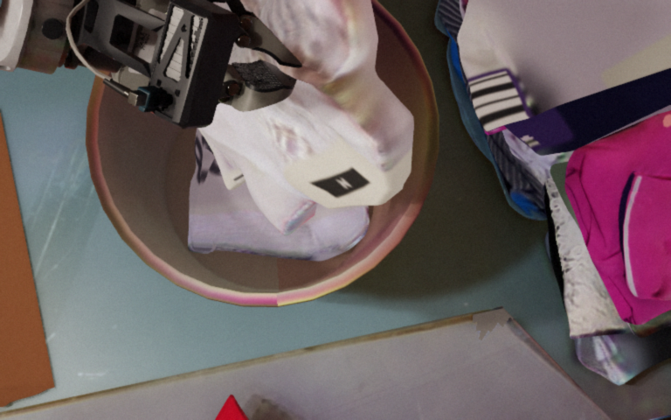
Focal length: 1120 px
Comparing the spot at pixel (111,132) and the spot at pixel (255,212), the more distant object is the spot at pixel (255,212).
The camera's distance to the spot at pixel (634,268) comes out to 41.9 in.
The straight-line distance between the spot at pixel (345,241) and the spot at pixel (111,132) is 12.3 in.
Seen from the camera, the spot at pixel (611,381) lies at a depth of 47.4 in.
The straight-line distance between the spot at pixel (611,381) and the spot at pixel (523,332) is 4.5 in.
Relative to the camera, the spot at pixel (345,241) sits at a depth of 47.4 in.
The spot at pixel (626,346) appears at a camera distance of 47.3 in.
